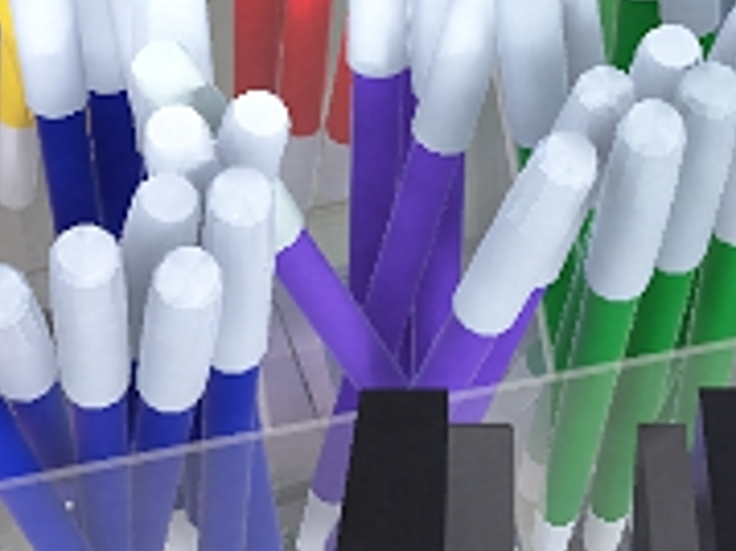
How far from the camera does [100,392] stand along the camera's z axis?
0.910 ft

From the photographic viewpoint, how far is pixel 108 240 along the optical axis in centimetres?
25.0

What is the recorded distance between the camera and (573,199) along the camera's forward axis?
10.21 inches

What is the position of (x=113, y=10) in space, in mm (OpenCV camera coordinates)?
(-38, -39, 294)

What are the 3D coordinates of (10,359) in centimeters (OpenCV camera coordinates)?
(-4.7, 1.1, 26.5)

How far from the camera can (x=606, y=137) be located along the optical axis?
0.867 ft

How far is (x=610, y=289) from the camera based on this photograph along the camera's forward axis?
284mm

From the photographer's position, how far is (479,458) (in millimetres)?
89

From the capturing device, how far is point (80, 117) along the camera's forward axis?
12.32 inches

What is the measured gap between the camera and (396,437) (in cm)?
9.0

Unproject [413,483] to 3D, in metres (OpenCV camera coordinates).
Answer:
(0.002, 0.009, 0.088)

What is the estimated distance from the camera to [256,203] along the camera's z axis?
0.823ft
